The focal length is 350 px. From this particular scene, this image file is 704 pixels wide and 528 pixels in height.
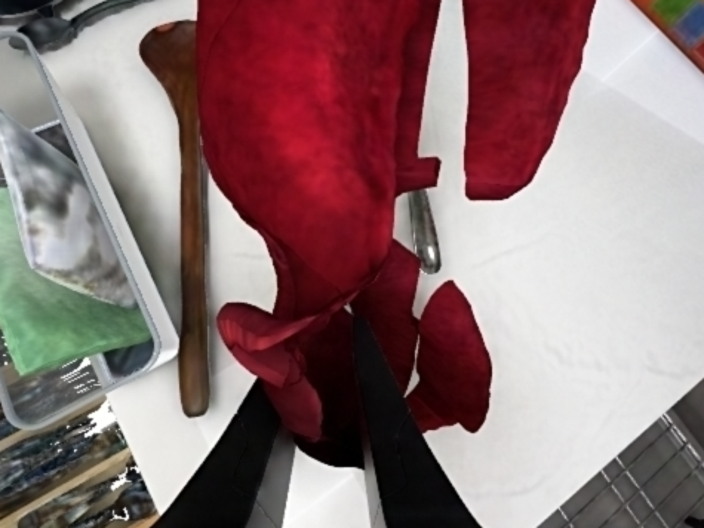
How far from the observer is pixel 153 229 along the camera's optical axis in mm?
253

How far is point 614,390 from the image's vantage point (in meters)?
0.252

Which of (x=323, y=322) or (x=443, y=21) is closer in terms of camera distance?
(x=323, y=322)

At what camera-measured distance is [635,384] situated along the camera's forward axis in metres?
0.254

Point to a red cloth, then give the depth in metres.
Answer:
(271,49), 0.067 metres

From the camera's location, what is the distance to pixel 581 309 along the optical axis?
265 mm

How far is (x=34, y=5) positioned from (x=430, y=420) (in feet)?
1.371

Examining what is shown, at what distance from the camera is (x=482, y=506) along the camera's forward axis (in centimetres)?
22.7

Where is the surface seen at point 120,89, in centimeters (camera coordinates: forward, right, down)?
(27.9, -18.7, -14.1)

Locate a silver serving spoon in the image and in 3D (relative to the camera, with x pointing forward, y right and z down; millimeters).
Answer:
[415, 198], at (268, 49, -51)

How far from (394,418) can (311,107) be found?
6.9 cm

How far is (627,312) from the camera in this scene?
0.876 feet

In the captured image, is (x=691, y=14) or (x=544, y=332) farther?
(x=691, y=14)

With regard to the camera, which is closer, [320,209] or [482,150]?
[320,209]

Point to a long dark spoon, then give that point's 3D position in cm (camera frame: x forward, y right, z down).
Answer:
(40, 31), at (28.1, -25.6, -19.1)

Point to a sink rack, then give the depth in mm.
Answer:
[703, 525], 442 mm

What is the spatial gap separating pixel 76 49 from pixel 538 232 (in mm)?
406

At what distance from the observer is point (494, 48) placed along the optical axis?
0.090m

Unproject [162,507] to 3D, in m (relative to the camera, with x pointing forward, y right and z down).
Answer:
(0.212, -0.114, 0.146)

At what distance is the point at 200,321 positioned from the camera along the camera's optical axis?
230 mm

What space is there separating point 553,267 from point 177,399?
0.284m

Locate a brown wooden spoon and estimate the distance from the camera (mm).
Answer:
(180,85), 277 mm
